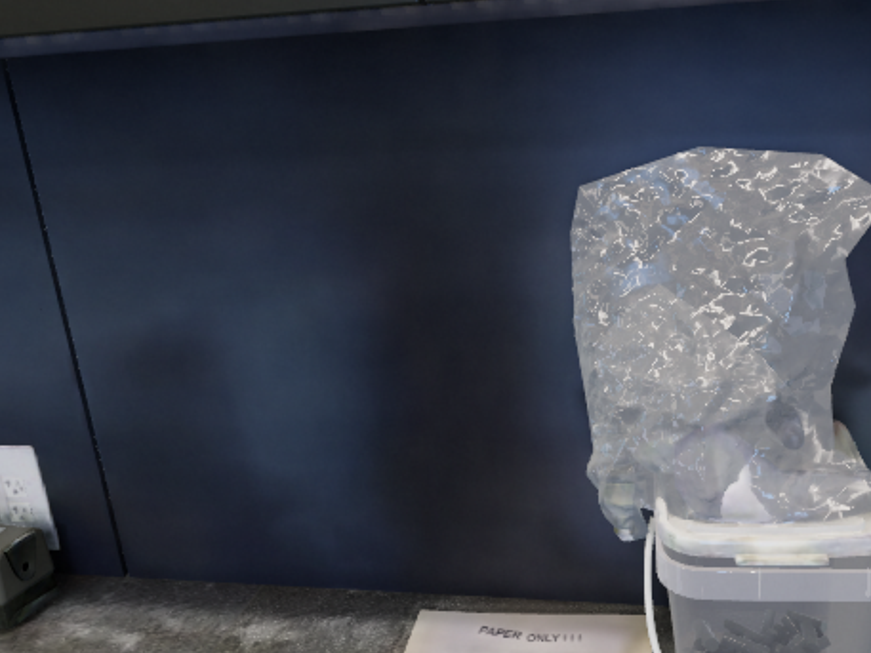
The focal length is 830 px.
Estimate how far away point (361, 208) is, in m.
0.88
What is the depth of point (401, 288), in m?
0.90
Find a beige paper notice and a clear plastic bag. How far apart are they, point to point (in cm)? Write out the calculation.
Beige paper notice: at (483, 644), depth: about 92.1 cm
Clear plastic bag: at (744, 385), depth: about 68.5 cm
Difference in the image plane: about 38.2 cm
Depth difference = 92.1 - 68.5 = 23.6 cm
Straight-line distance = sqrt(difference in the image plane^2 + depth difference^2) = sqrt(38.2^2 + 23.6^2) = 44.9 cm
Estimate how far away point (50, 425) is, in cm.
104.0
